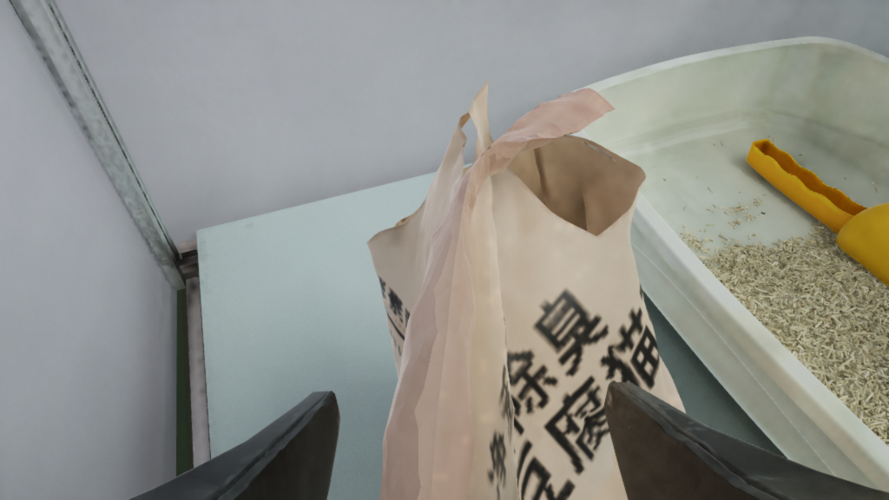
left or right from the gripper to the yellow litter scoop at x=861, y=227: Right
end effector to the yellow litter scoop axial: 25.8 cm
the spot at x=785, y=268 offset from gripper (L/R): Right by 26.3 cm
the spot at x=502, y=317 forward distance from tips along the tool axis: 1.3 cm
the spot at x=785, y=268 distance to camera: 45.1 cm
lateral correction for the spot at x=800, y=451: Right
